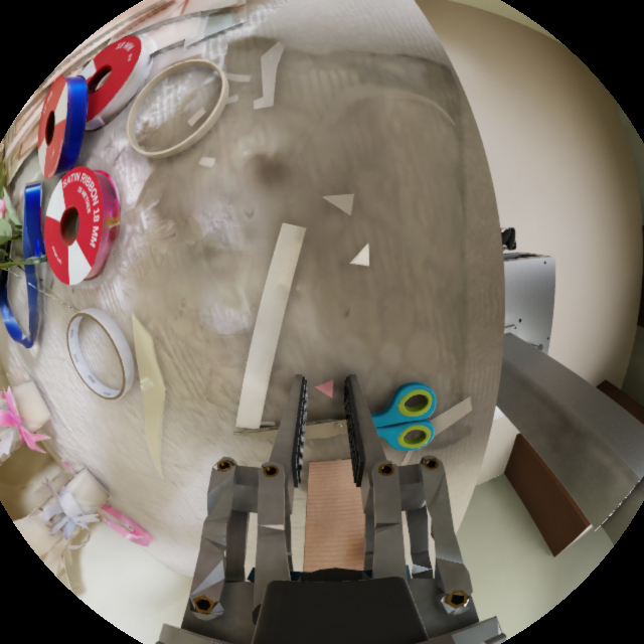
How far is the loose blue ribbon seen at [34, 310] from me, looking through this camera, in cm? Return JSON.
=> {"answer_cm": 13.9}
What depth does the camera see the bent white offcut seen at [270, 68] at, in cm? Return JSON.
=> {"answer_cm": 10.1}
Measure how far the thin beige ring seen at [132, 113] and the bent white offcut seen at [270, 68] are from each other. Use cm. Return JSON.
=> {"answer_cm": 10.4}
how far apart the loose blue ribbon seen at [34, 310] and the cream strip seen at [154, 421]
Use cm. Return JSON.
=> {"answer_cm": 18.2}
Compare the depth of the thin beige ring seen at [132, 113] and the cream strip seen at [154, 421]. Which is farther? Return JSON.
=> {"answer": "cream strip"}
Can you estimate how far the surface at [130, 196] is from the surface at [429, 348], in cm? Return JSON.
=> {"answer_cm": 23.5}
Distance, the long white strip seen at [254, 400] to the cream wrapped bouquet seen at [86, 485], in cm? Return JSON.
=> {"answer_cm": 38.9}
